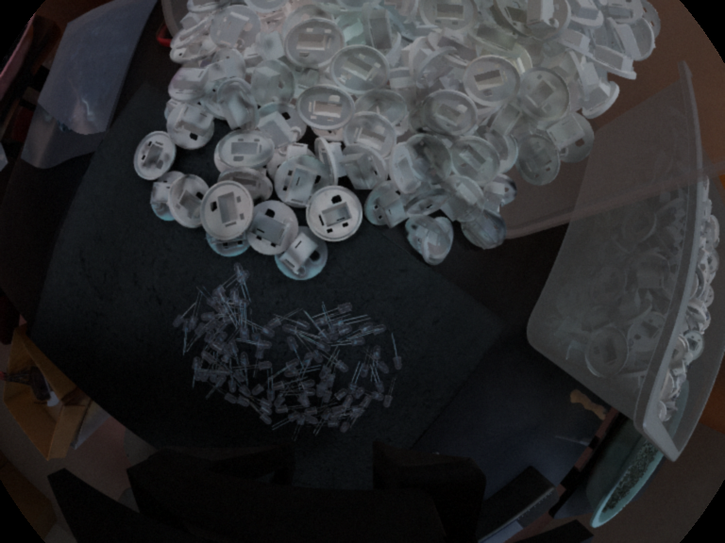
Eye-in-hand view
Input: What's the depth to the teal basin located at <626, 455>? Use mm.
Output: 227 millimeters
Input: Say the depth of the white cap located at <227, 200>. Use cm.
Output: 15.2 centimeters
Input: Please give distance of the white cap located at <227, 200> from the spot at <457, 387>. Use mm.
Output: 205 millimeters
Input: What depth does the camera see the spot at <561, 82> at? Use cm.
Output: 10.8 centimeters
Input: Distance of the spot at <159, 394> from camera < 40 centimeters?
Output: yes
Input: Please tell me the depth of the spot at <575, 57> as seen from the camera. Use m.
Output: 0.092 meters
